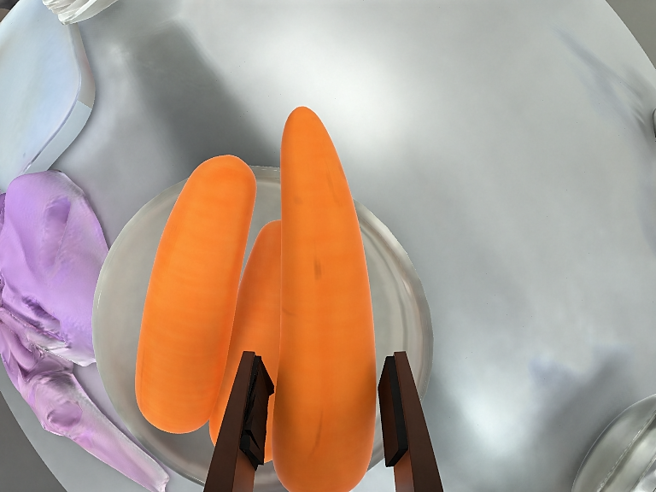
What's the as-the-crow-flies distance from the orange carrot @ (319, 302) to the bowl @ (592, 468)?
[1] 12.9 inches [2] 6.6 inches
[1] 12.9 inches
Compute the depth of the orange carrot @ (319, 302) in camera coordinates.
[1] 1.8 inches [2] 5.4 inches [3] 3.7 inches [4] 2.6 inches
[3] 3.7 inches
Compute the depth of the bowl @ (592, 468) in camera coordinates.
[1] 2.9 inches [2] 6.1 inches
[2] 6.1 inches
Please determine how far apart the spot at (444, 239) and the spot at (124, 342) are.
[1] 8.9 inches [2] 4.5 inches
[1] 8.9 inches
